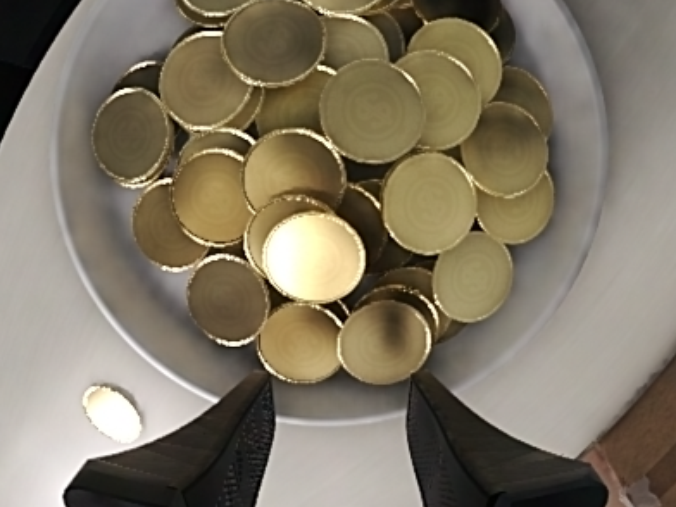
I'm trying to aim at the light grey plate at (92, 214) — tell me the sideways and up/down shift. Reply in plain English. In the wrist camera view, aligning the jaws with the light grey plate at (92, 214) takes a move of 93 millimeters left and 57 millimeters up.
How big is the sideways gap from the hand to the gold coin at (366, 347), and which way? Reply in plain English. I need to move sideways to line up with the gold coin at (366, 347), and the move is 9 millimeters right.
What is the two-direction offset between the gripper axis and the spot at pixel (645, 250)? Reply in plain English. Centering the claw on the spot at pixel (645, 250) means moving it 141 millimeters right and 41 millimeters up.
In this picture, how far from the camera is the light grey plate at (92, 214)? Reply in plain English. The camera is separated from the light grey plate at (92, 214) by 122 millimeters.
Tell me the along-axis distance from the gripper's tips to the gold coin at (366, 347). Reply in plain English. To be level with the gold coin at (366, 347), the gripper must still advance 19 millimeters.
